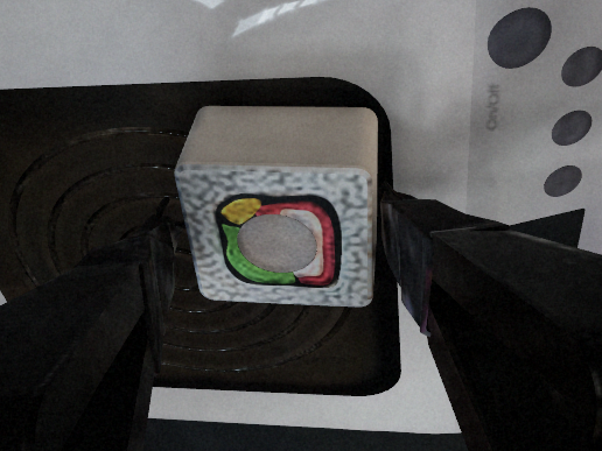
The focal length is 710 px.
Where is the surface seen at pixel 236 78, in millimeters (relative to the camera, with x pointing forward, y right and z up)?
(145, -13, 30)

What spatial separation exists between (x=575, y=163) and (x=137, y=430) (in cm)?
10.6

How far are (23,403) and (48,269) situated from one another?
0.129 meters

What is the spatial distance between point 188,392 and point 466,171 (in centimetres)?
12.3

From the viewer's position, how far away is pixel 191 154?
0.437 ft

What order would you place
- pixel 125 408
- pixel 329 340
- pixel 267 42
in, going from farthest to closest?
pixel 329 340 → pixel 267 42 → pixel 125 408

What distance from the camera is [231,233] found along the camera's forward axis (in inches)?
5.55

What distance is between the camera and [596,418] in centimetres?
7.5

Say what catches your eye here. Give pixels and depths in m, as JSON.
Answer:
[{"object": "small white block", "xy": [247, 218], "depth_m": 0.138}]

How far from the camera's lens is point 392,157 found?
0.504 feet

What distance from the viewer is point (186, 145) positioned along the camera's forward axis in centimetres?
13.7

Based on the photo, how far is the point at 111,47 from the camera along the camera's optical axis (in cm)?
14.3

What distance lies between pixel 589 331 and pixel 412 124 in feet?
0.251

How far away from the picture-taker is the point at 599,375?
0.245ft

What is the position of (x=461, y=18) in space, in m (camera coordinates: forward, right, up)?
(0.130, 0.029, 0.038)

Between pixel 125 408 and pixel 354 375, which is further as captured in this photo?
pixel 354 375

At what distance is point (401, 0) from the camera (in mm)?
129

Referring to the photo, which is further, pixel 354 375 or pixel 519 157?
pixel 354 375
